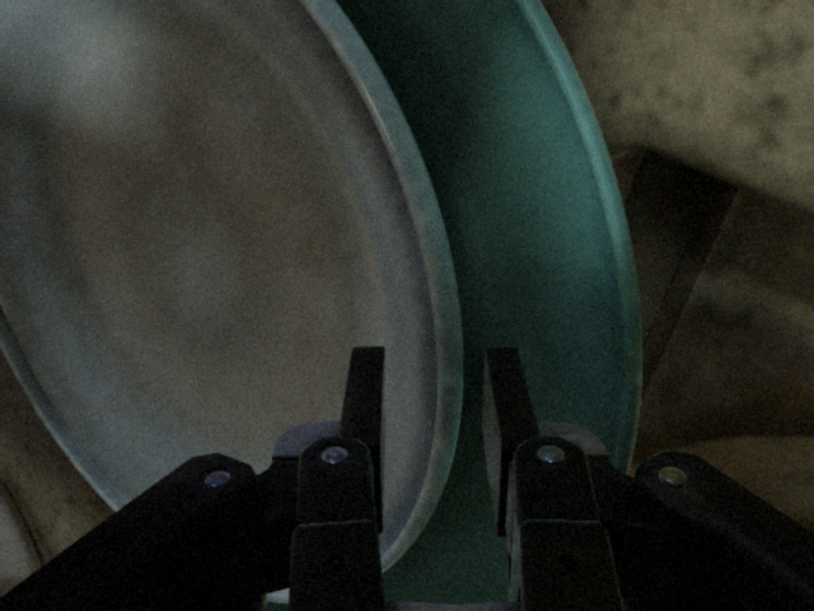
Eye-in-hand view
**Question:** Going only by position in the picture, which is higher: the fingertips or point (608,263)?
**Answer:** Point (608,263) is higher in the picture.

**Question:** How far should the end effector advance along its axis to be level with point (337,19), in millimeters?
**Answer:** 26 millimeters or so.

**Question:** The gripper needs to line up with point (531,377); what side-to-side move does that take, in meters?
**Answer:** Probably 0.024 meters to the right.

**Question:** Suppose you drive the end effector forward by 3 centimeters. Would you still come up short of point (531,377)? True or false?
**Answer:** false

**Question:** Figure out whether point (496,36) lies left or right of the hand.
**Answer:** It's right for point (496,36).

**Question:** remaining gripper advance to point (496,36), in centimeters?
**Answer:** About 1.9 centimeters.

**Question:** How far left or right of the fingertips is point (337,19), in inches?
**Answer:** That's 0.8 inches to the left.

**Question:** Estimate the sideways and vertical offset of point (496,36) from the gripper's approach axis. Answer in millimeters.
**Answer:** It's 12 millimeters to the right and 71 millimeters up.

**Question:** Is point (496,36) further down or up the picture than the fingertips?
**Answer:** Point (496,36) is further up in the picture.

